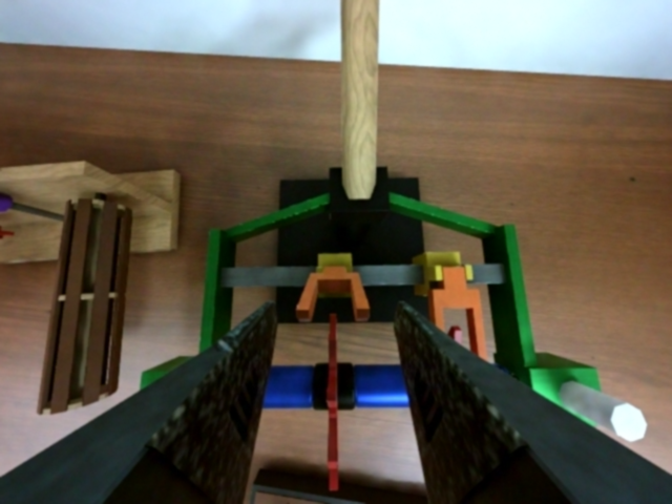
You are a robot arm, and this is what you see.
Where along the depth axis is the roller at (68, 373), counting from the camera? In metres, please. 0.164 metres
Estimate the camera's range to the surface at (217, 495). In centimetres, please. 5.1 centimetres
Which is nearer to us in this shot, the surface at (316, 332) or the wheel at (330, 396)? the wheel at (330, 396)
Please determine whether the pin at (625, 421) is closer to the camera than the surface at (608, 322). yes
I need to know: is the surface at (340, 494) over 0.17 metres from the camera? yes
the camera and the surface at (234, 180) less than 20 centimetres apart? no
